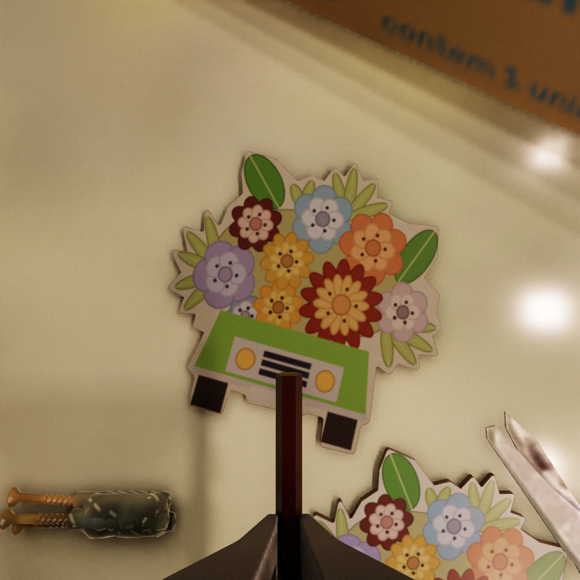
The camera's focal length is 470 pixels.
1. I want to know how far the green jeep cutout at (338,300) is from the camera.
1) 4 inches
2) 7 inches
2
2. Seen from the camera, which is farther off, the dark brown pencil at (290,533) or the point at (1,402)?
1) the dark brown pencil at (290,533)
2) the point at (1,402)
2
3. If I'm looking through this camera, how far away is the point at (145,392)?
1) 32 inches
2) 8 inches
3) 4 inches
4) 16 inches
2
4. Give an estimate of the distance between the dark brown pencil at (290,533) and the point at (367,75).
1) 10 inches
2) 7 inches
3) 5 inches
4) 3 inches
2
5. Where along the depth axis is the point at (461,513), counting from the camera?
1) 4 inches
2) 23 inches
3) 7 inches
4) 13 inches
3
6. Judge whether the point at (503,336) lies more than 5.2 inches away from the camera.
1) No
2) Yes
2
7. Give me the depth of the point at (371,242).
1) 5 inches
2) 15 inches
3) 11 inches
4) 7 inches
4
